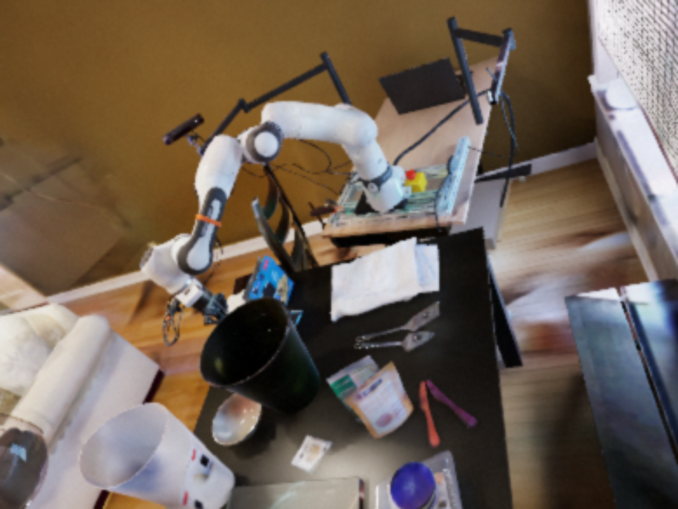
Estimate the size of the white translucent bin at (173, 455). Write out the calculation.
Physical size ≈ 36.8 cm
Opposite edges: (91, 435), (233, 474)
Size in the image = sqrt((233 - 91)^2 + (474 - 435)^2) = 147 px
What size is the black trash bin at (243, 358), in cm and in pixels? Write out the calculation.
Physical size ≈ 31.7 cm
Opposite edges: (212, 329), (317, 371)
Size in the image = sqrt((317 - 212)^2 + (371 - 329)^2) = 113 px
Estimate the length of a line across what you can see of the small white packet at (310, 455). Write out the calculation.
Physical size ≈ 8.3 cm
Opposite edges: (303, 468), (320, 439)
Size in the image = sqrt((320 - 303)^2 + (468 - 439)^2) = 34 px
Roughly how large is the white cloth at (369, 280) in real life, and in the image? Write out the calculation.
Physical size ≈ 37.4 cm
Opposite edges: (331, 292), (437, 261)
Size in the image = sqrt((437 - 331)^2 + (292 - 261)^2) = 110 px
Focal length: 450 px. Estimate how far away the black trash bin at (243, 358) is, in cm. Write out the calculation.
Depth = focal length * physical size / size in the image = 450 * 31.7 / 113 = 126.2 cm
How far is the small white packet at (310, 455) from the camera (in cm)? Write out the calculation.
Depth = focal length * physical size / size in the image = 450 * 8.3 / 34 = 109.9 cm
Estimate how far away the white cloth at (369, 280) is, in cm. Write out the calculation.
Depth = focal length * physical size / size in the image = 450 * 37.4 / 110 = 153.0 cm
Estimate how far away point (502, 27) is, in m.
2.107
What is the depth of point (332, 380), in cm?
107.0
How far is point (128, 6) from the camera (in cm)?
222.6
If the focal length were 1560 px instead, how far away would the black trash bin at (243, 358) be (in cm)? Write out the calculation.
Depth = focal length * physical size / size in the image = 1560 * 31.7 / 113 = 437.6 cm
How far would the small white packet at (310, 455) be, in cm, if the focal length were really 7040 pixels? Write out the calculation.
Depth = focal length * physical size / size in the image = 7040 * 8.3 / 34 = 1718.6 cm
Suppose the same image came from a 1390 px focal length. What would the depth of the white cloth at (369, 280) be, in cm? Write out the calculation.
Depth = focal length * physical size / size in the image = 1390 * 37.4 / 110 = 472.6 cm
